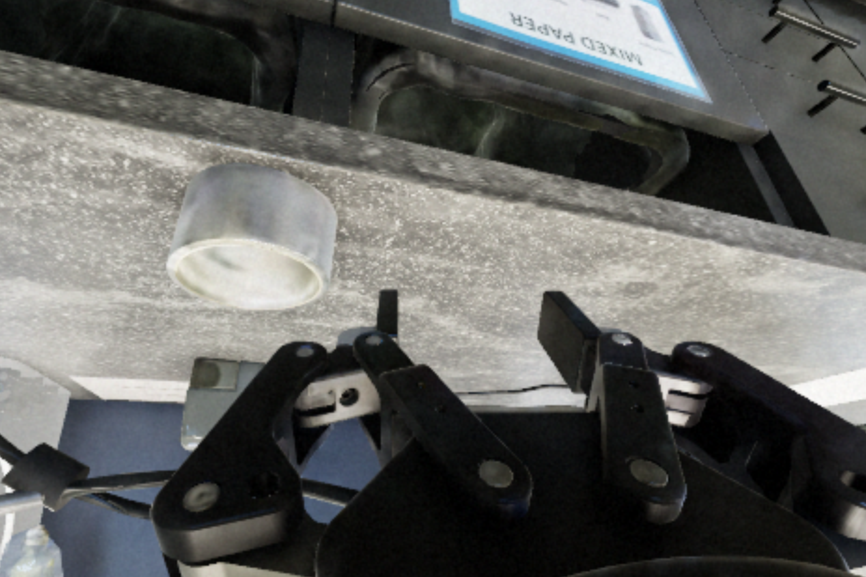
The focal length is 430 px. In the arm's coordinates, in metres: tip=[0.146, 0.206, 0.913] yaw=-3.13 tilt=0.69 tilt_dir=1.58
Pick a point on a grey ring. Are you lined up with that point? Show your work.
Grey ring: pixel (247, 211)
Where the gripper would land, going straight down: above the picture
Error right in the picture ≈ -0.103 m
Error up in the picture ≈ -0.022 m
Picture right, in the arm's axes = (cos(yaw), sin(yaw)) = (cos(-3.13), sin(-3.13)) = (-1.000, -0.012)
Picture up, in the arm's axes = (-sin(yaw), cos(yaw)) = (0.012, -1.000)
Move = error right × picture right + error up × picture up = -0.103 × (-1.000, -0.012) + (-0.022) × (0.012, -1.000) = (0.103, 0.023) m
Goal = tip + move = (0.146, 0.206) + (0.103, 0.023) = (0.249, 0.229) m
Distance to move = √(0.103² + 0.023²) = 0.106 m
Lined up (within 0.02 m)? 0.106 ≥ 0.02, so no
